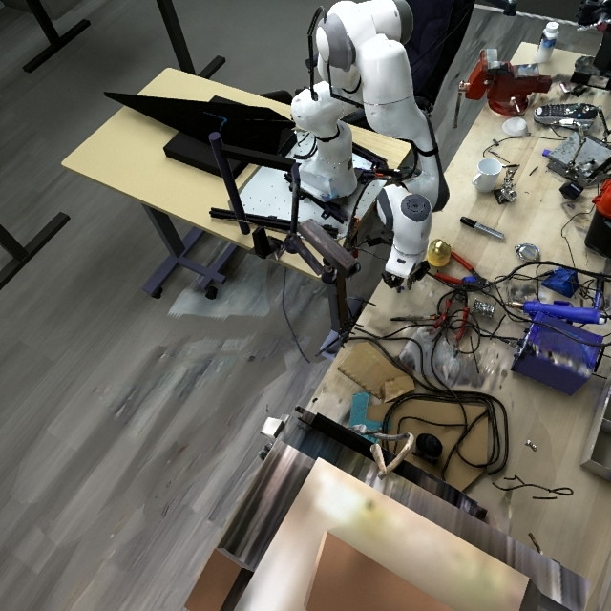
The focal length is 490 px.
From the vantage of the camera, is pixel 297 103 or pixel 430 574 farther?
pixel 297 103

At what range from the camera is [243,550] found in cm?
77.1

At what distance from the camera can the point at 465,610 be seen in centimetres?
66.4

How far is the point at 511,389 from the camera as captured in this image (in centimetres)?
124.9

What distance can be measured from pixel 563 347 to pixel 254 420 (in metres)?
1.389

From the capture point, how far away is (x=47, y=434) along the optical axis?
224.9 cm

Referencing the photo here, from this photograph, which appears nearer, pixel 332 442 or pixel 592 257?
pixel 332 442

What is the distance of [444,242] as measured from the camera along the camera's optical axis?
145.5cm

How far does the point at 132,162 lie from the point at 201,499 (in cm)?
139.9

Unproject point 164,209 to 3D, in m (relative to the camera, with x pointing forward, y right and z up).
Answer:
(1.764, -0.511, 0.348)

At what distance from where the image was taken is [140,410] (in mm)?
2261

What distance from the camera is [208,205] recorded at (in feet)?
5.754

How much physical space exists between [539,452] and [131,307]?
206.0 cm

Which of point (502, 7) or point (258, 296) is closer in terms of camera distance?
point (502, 7)

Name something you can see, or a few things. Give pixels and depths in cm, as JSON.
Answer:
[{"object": "soldering stand", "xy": [505, 196], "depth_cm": 149.6}, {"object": "offcut", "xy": [363, 373], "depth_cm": 130.7}, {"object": "red bench vise", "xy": [511, 81], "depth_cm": 168.2}]

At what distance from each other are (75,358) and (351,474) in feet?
6.654

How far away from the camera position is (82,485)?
211.2 cm

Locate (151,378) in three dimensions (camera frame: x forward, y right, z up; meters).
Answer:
(2.338, -0.741, -0.351)
